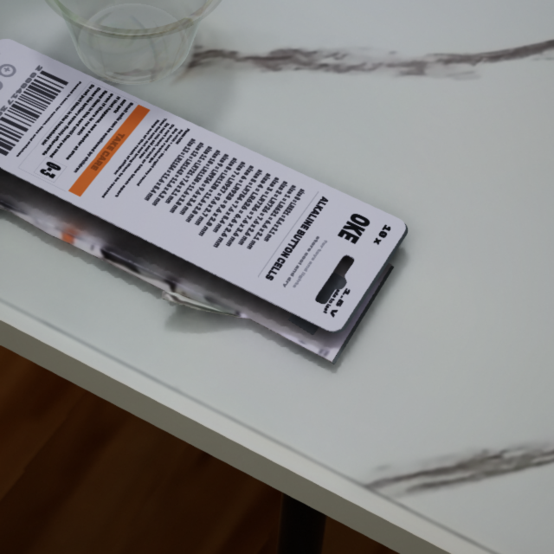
Operator: Quick one: depth of the white battery card pack @ <48, 106>? No need to be exact.
Robot: Approx. 32 in
Operator: I'd like to know the distance between the white battery card pack @ <48, 106> and pixel <238, 218>. No need to be exact.
Robot: Approx. 3 in
Operator: Please tell me the depth of pixel <238, 218> as seen from the camera. No need to be exact.
Robot: Approx. 31 in
Operator: distance camera pixel <260, 240>
No need to be exact.
Robot: Approx. 31 in
Operator: Pixel <366, 246> closer than 20 in to the lens? (Y/N)
Robot: N
